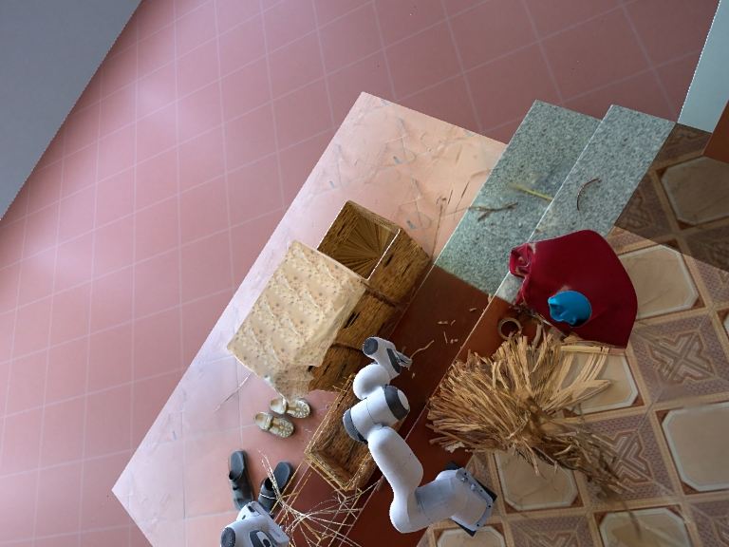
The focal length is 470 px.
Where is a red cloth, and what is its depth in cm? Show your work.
Position in the image: (574, 254)
Endpoints: (556, 331), (595, 231)
Apparent span = √((595 − 556)² + (331 − 231)²) = 107 px
True span ≈ 39.9 cm
Depth = focal length × true span / apparent span = 470 × 39.9 / 107 = 175.3 cm
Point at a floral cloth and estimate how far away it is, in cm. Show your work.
Position in the image: (295, 289)
Endpoints: (262, 378), (336, 261)
Apparent span = √((336 − 262)² + (378 − 261)²) = 138 px
True span ≈ 56.6 cm
Depth = focal length × true span / apparent span = 470 × 56.6 / 138 = 192.8 cm
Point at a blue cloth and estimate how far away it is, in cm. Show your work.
Position in the image: (570, 301)
Endpoints: (567, 291), (573, 327)
Apparent span = √((573 − 567)² + (327 − 291)²) = 36 px
True span ≈ 13.6 cm
Depth = focal length × true span / apparent span = 470 × 13.6 / 36 = 177.6 cm
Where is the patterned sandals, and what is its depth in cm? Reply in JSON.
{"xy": [303, 409], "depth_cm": 239.4}
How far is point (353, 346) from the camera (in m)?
2.213
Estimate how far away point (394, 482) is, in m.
1.408
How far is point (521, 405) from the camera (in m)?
1.682
